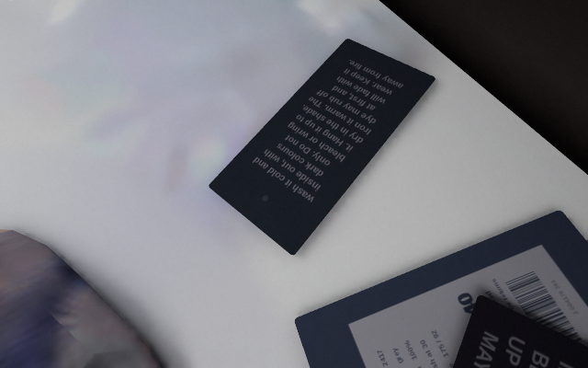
Please tell me the depth of the black tag card at pixel x=289, y=192 as seen from the camera. Report lengths in mm. Tell me briefly. The camera is 154 millimetres from the black tag card at pixel x=289, y=192.
Tell me: point x=1, y=165 or point x=401, y=148, which is nearer the camera? Tell me briefly. Point x=401, y=148 is closer.
From where this photo was taken, how far away is point x=304, y=31? Report lengths in mm. Tell me briefly. 202 millimetres from the camera.
I'd like the distance from the camera to point x=170, y=258. Report lengths in mm. Tell me briefly. That's 152 millimetres.
Of the two, point x=73, y=70 and point x=39, y=283, which one is farther back? Tell me briefly. It would be point x=73, y=70.
Looking at this photo, what's the depth of point x=138, y=244? Report lengths in mm. Tell me briefly. I'd estimate 158 millimetres.
